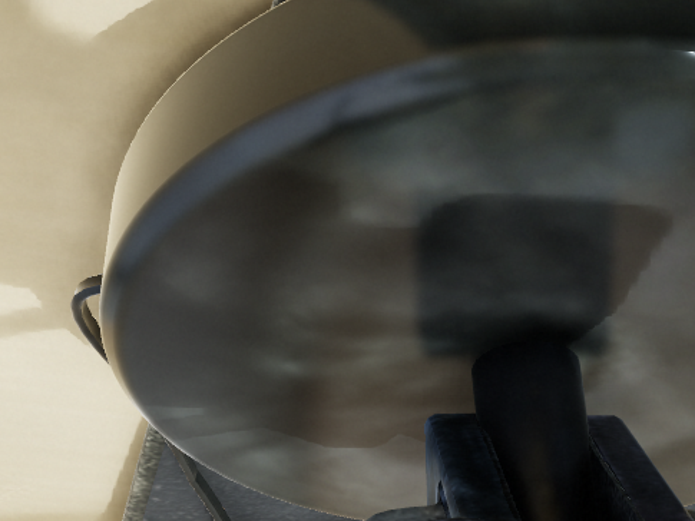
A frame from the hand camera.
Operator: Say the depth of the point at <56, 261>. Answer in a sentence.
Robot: The point at <56, 261> appears at a camera distance of 7.5 inches.
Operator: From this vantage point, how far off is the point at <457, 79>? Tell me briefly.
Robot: The point at <457, 79> sits 4.8 inches from the camera.
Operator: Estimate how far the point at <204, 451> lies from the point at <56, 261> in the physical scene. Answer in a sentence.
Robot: The 3D distance between the point at <56, 261> and the point at <204, 451> comes to 1.6 inches.
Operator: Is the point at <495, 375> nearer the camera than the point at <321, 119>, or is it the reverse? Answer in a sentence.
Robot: In the depth comparison of the point at <495, 375> and the point at <321, 119>, the closer one is the point at <321, 119>.
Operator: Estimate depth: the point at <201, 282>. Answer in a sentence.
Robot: The distance between the camera and the point at <201, 282> comes out to 5.9 inches.
